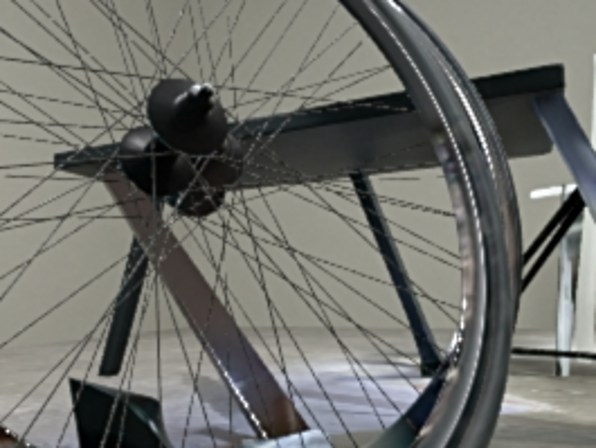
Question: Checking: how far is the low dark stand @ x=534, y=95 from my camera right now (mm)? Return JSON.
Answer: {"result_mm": 939}

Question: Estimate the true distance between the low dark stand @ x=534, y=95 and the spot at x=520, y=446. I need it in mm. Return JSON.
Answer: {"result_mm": 476}

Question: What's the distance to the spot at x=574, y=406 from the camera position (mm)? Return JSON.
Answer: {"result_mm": 1141}

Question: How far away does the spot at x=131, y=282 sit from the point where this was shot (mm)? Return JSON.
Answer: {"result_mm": 1450}

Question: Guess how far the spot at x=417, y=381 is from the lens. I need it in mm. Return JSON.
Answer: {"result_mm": 1422}

